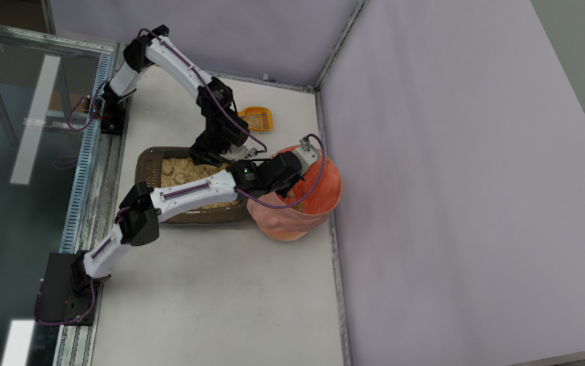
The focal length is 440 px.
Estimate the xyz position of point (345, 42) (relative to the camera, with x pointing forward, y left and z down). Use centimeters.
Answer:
(165.3, -20.0, -53.3)

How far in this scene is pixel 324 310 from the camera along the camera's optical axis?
138.5 cm

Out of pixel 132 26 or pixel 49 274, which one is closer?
pixel 49 274

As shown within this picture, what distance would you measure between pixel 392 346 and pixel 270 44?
1159 millimetres

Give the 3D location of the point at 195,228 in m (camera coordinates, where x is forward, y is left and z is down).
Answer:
(1.377, 0.308, 0.143)

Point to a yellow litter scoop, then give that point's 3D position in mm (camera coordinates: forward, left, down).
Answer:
(246,111), at (1651, 175, -272)

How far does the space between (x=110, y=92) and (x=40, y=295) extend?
616 millimetres

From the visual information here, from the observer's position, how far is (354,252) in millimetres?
1421

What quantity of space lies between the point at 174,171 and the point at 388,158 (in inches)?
26.93

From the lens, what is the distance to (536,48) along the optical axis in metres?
0.801

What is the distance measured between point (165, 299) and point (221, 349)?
0.700 ft

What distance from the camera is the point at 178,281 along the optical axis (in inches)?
50.47

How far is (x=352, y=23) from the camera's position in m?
1.587

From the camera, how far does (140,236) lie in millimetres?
916

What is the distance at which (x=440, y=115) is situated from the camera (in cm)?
105.6

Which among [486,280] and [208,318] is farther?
[208,318]

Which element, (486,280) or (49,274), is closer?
(486,280)

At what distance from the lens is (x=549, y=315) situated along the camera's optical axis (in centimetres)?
72.0
